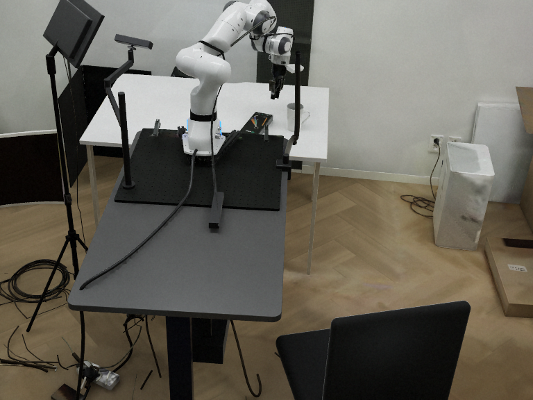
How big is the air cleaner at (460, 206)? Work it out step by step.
True size ≈ 60.3 cm
Endpoints: (453, 249), (472, 143)
Size in pixels = sqrt((472 - 453)^2 + (249 - 143)^2) = 108 px
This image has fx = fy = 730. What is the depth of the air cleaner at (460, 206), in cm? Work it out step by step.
Distance = focal length * true size / size in pixels = 730 * 60.3 / 108 = 407.6 cm
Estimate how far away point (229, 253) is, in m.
2.603
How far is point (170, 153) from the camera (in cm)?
315.7
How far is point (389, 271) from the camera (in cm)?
394.9
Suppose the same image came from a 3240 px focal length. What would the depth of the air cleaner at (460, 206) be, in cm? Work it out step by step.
Distance = focal length * true size / size in pixels = 3240 * 60.3 / 108 = 1809.0 cm
